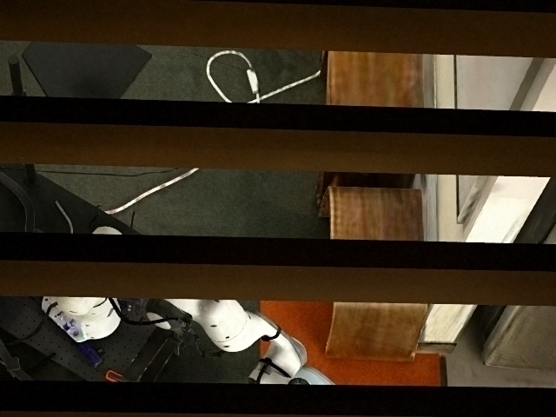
Distance of the spot at (431, 380) relative to the spot at (520, 354)?
a) 1.04 m b) 0.20 m c) 0.59 m d) 0.34 m
d)
Distance of the spot at (307, 74) relative to the spot at (254, 220)?
a) 2.14 m b) 1.16 m c) 3.96 m d) 0.62 m
d)
Distance of the spot at (536, 44) relative to the spot at (129, 181)?
a) 6.38 m b) 3.01 m
b)
Estimate depth: the spot at (536, 44).
a) 4.40 m b) 2.49 m c) 1.41 m d) 0.80 m
b)
Find the depth of the spot at (180, 59).
a) 5.56 m b) 10.69 m c) 2.89 m d) 20.54 m
a)
Depth estimate for the spot at (254, 220), please.
a) 8.96 m b) 5.32 m
b)
